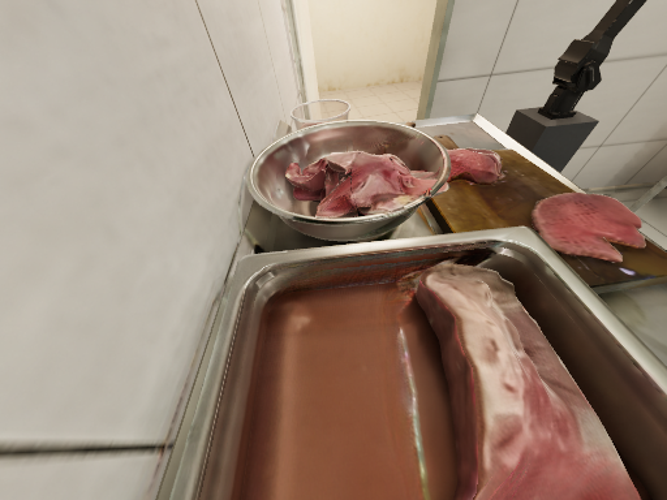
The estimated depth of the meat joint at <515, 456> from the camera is 135 mm.
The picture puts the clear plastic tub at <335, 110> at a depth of 579 mm.
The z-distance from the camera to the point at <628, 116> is 1265 mm.
